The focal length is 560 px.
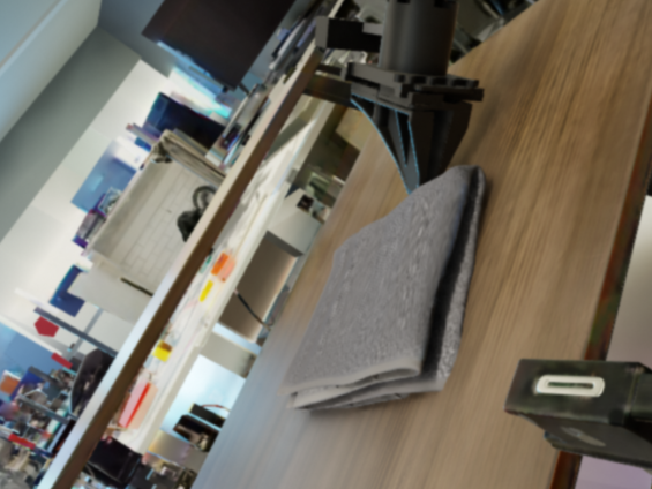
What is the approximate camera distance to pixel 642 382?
11.5 cm

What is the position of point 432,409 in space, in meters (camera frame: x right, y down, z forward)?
(0.061, 0.095, 0.315)

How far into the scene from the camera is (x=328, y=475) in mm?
369

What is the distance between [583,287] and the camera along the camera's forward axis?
0.270m

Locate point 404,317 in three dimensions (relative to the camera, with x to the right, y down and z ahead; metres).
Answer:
(0.049, 0.046, 0.345)

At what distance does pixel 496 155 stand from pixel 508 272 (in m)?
0.131

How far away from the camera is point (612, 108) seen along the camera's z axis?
334 mm

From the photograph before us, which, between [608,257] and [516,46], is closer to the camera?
[608,257]

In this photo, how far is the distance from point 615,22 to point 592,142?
0.384 feet

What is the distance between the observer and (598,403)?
0.121m

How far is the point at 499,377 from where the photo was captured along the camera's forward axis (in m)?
0.284

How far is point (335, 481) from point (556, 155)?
0.838ft

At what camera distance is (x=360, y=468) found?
1.121ft

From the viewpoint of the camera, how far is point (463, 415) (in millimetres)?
290

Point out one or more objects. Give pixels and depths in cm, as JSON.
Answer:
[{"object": "grey towel", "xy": [396, 343], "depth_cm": 33.6}]

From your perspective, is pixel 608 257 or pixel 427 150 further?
pixel 427 150

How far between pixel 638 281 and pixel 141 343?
1037 mm

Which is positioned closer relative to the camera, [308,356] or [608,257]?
[608,257]
